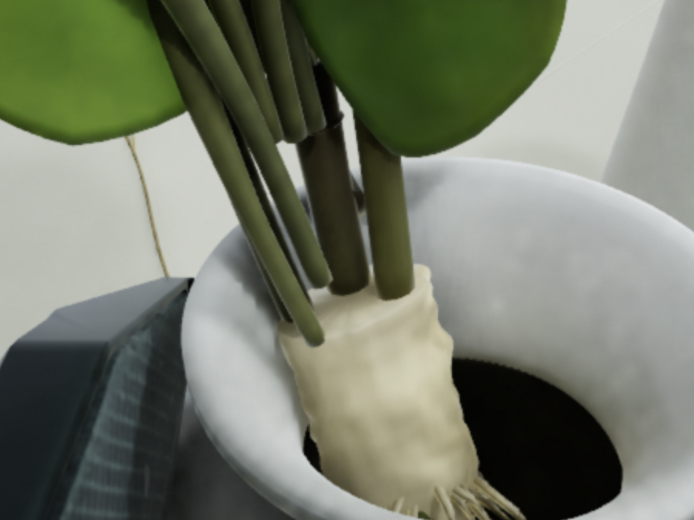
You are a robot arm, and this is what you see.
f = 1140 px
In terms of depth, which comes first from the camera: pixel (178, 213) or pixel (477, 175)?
pixel (477, 175)
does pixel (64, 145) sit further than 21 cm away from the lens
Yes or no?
Yes
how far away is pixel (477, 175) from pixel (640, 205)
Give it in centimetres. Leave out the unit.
1.5
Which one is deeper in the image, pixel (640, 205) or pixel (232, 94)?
pixel (640, 205)
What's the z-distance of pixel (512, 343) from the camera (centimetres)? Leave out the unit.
10.8
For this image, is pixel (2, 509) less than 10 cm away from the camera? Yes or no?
Yes
